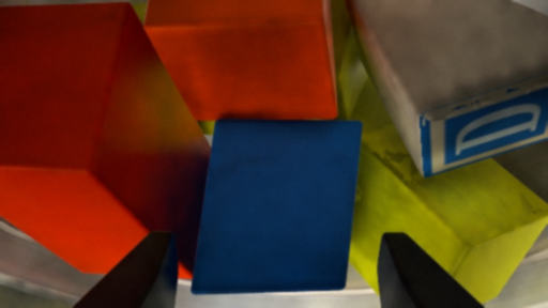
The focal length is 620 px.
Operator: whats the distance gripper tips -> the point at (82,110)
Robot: Around 4 centimeters to the point at (82,110).
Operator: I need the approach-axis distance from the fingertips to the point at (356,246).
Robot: 2 centimeters.
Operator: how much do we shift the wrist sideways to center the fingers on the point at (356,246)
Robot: That's 2 centimeters right.
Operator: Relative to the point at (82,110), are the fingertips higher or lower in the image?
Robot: In the image, the fingertips appear lower than the point at (82,110).
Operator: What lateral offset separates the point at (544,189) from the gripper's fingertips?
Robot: Approximately 6 centimeters right.
